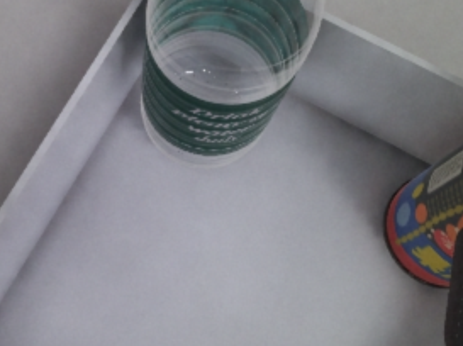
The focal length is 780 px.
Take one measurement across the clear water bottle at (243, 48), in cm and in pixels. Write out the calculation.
Actual size ≈ 5.5 cm
Edges: (145, 21), (301, 64)
Size in pixels = √((301 - 145)² + (64 - 21)²) = 162 px
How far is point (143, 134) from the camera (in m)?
0.376
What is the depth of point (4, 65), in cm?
39.0
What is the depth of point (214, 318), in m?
0.349
